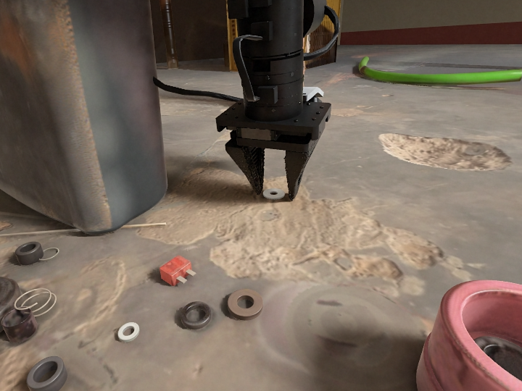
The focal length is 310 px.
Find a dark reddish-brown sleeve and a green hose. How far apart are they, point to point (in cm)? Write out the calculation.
Dark reddish-brown sleeve: at (12, 322), depth ≈ 20.6 cm
Green hose: at (473, 77), depth ≈ 86.2 cm
Difference across the image ≈ 91.5 cm
Depth difference = 86.2 - 20.6 = 65.6 cm
Total distance = √(difference across the image² + depth difference²) = √(91.5² + 65.6²) = 112.6 cm
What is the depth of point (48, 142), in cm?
26.8
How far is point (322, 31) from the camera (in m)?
1.67
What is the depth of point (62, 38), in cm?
22.6
